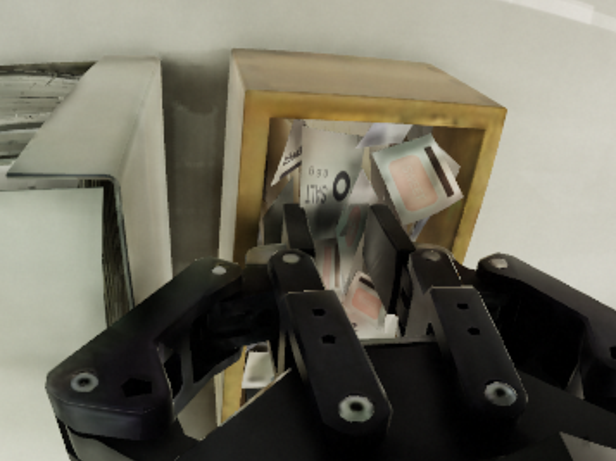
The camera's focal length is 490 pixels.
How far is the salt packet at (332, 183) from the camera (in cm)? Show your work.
True span ≈ 1.8 cm
Opposite edges: (300, 182), (355, 184)
Apparent span = √((355 − 300)² + (184 − 182)²) = 55 px
Distance = focal length × true span / apparent span = 490 × 1.8 / 55 = 16.0 cm
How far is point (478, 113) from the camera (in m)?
0.146
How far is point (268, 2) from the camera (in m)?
0.186
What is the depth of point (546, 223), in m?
0.250
